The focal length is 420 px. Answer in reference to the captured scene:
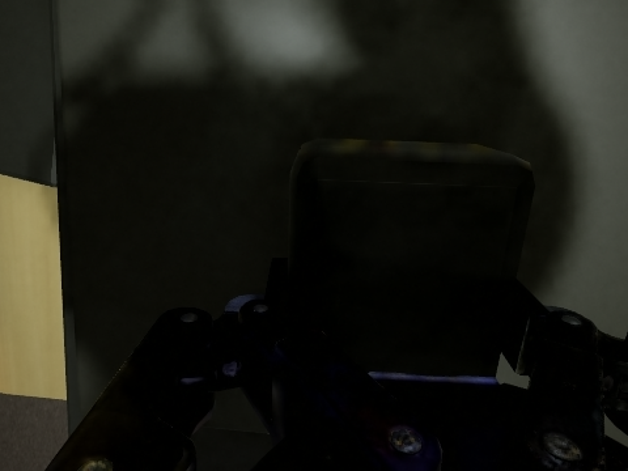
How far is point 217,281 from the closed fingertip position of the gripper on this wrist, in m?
0.086

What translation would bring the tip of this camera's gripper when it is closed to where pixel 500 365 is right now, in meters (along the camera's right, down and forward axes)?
(0.071, 0.051, 0.054)

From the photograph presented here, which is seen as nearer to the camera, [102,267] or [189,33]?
[189,33]

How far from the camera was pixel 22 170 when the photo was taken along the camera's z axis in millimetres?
274

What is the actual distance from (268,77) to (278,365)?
0.442ft

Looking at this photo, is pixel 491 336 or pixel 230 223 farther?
pixel 230 223

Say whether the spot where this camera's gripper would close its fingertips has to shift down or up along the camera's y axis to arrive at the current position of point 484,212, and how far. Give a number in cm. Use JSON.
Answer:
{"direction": "up", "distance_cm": 2.4}

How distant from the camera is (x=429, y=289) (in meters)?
0.128

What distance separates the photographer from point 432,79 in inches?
7.34

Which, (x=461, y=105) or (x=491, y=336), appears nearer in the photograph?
(x=491, y=336)

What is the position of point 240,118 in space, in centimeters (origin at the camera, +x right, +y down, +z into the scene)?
(-3.4, -5.3, 19.1)

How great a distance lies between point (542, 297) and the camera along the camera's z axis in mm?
215

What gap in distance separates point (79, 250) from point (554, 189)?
0.231 m

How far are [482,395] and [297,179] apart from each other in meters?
0.071

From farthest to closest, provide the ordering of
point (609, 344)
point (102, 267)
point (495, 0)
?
point (102, 267) → point (495, 0) → point (609, 344)

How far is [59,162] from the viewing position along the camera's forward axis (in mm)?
222

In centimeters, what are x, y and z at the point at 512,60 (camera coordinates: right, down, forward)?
(8.5, -7.5, 18.5)

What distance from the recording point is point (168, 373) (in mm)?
89

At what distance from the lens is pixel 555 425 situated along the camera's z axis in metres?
0.075

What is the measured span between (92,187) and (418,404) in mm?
179

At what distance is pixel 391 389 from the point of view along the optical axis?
9.2 centimetres

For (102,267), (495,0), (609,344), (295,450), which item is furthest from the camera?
(102,267)

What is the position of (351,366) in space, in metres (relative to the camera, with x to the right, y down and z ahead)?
(0.008, 0.027, 0.087)

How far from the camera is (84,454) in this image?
0.068m

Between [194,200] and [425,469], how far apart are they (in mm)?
164

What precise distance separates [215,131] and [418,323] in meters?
0.124

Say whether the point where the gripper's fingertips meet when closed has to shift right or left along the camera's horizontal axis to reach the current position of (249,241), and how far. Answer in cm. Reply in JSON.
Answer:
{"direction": "left", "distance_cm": 5.8}
